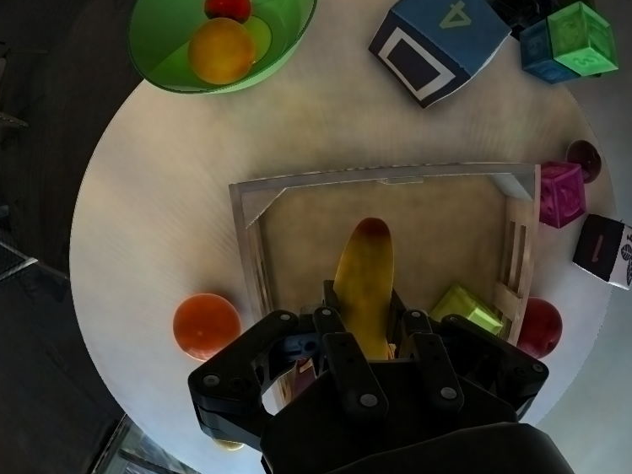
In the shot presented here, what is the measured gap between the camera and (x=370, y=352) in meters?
0.14

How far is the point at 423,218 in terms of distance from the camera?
0.867ft

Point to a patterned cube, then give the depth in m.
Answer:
(415, 53), 0.174 m

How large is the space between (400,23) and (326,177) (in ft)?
0.43

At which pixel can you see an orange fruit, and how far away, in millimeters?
(230,52), 180 millimeters

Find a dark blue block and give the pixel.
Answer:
[541, 46]

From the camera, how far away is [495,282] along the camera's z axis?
11.11 inches

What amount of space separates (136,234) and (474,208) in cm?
37.1

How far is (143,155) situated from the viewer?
0.830 ft

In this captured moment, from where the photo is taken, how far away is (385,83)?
0.24m

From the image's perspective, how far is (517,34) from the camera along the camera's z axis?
27.3 centimetres

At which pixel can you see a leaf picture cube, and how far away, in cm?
[618, 254], 19.8 cm

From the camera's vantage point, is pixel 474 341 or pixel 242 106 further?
pixel 242 106

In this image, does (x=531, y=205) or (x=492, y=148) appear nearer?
(x=531, y=205)

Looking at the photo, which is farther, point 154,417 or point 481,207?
point 154,417

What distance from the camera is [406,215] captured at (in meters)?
0.26

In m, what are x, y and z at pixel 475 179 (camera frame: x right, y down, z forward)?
(0.164, -0.059, 0.253)

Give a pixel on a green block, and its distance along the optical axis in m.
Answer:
[570, 48], 0.143 m

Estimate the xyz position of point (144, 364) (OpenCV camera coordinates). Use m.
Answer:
(-0.247, 0.184, 0.325)

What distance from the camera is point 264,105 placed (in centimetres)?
24.3

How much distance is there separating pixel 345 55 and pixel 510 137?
198 mm

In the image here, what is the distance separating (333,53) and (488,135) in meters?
0.18
